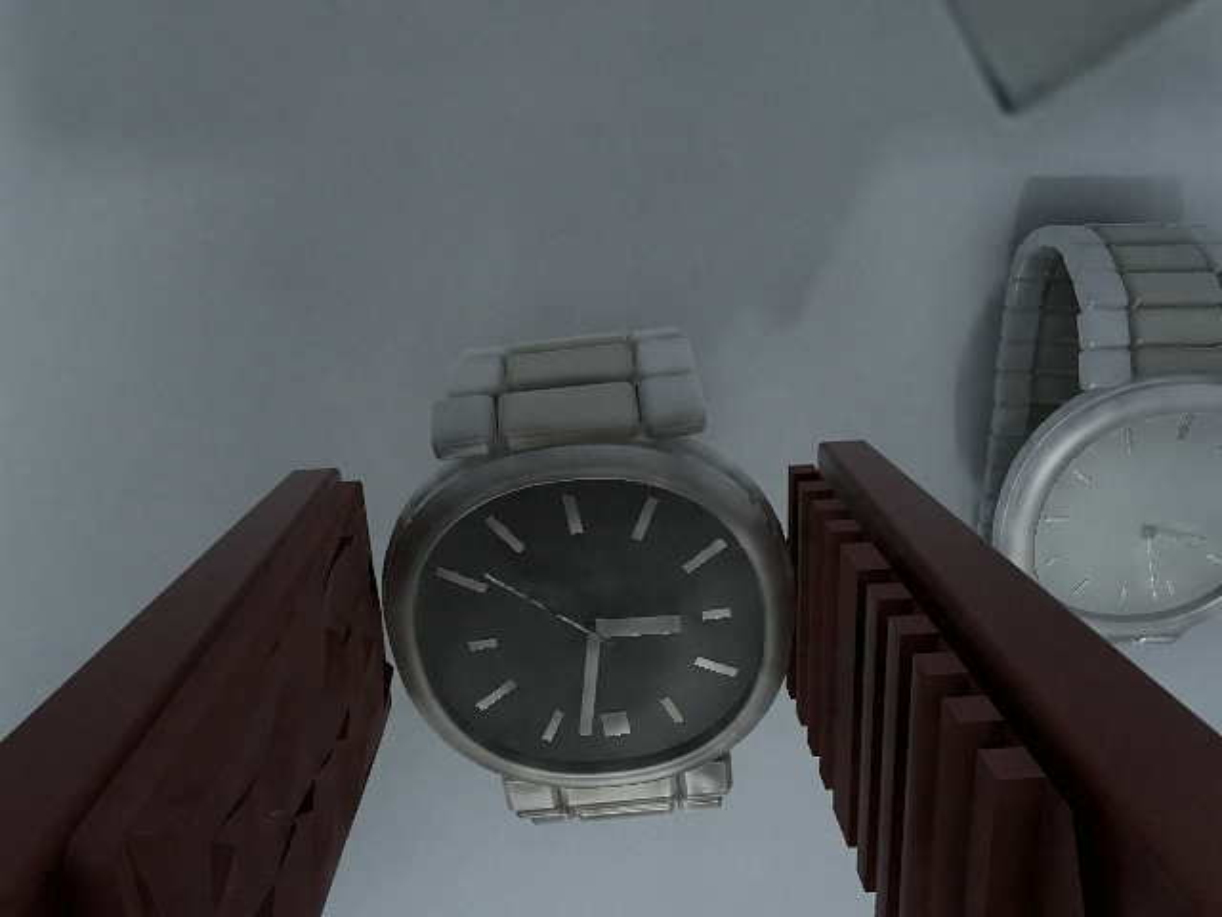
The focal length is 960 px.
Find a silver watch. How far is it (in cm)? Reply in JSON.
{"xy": [625, 562], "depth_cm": 7.4}
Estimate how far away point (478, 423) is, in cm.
6.9
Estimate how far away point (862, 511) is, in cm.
6.6
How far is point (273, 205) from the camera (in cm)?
12.5
